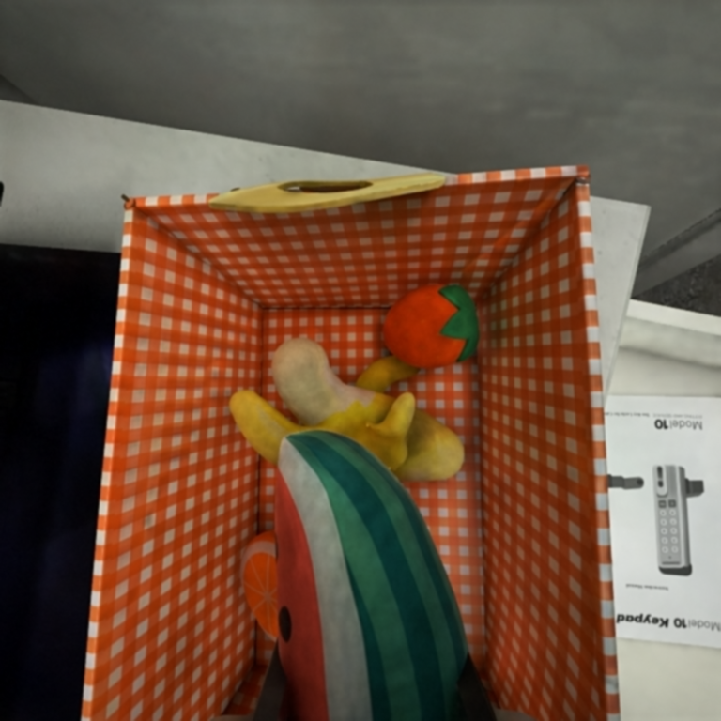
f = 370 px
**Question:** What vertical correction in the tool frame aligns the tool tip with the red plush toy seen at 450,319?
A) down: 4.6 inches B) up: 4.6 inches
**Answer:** B

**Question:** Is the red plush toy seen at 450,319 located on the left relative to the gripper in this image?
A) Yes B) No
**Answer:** B

